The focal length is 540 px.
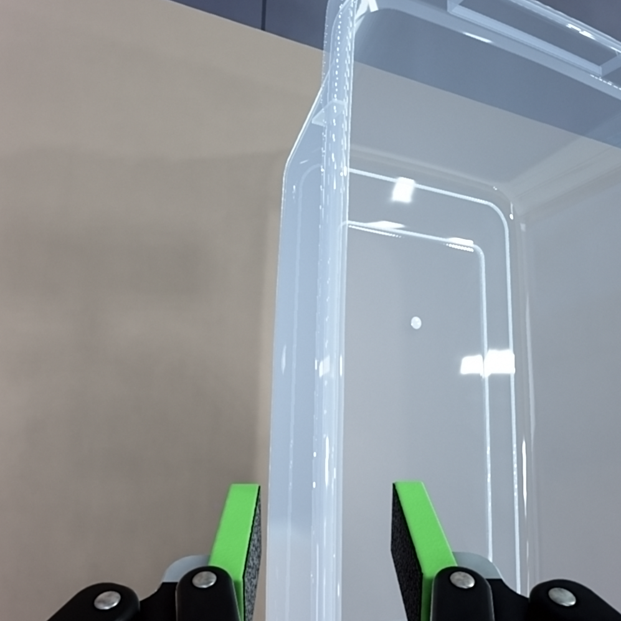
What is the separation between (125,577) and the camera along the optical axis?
216 millimetres

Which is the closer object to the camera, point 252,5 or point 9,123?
point 9,123

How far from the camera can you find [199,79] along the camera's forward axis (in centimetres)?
25.8

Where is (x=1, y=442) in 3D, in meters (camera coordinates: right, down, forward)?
(-0.116, 0.050, 0.203)

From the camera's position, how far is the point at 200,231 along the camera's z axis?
24.8cm

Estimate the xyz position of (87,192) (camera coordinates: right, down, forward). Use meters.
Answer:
(-0.094, -0.050, 0.229)

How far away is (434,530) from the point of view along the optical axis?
133 mm

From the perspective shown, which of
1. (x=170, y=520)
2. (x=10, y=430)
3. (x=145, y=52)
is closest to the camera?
(x=10, y=430)

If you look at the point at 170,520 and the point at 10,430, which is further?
the point at 170,520

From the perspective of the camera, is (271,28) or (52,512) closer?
(52,512)

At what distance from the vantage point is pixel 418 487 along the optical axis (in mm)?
154

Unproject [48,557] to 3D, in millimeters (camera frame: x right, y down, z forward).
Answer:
(-100, 94, 205)

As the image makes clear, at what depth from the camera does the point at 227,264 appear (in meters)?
0.252

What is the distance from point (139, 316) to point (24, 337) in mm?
44

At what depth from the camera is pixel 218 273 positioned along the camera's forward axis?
25.0 cm

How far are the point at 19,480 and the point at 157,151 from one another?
0.484 ft

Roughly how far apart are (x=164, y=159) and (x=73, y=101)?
4.3 centimetres

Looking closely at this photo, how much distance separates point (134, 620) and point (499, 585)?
0.253ft

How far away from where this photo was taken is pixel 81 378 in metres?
0.218

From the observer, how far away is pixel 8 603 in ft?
0.648

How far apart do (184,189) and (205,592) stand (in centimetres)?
18.2

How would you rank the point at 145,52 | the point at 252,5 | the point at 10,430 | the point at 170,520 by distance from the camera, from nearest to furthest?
the point at 10,430 < the point at 170,520 < the point at 145,52 < the point at 252,5
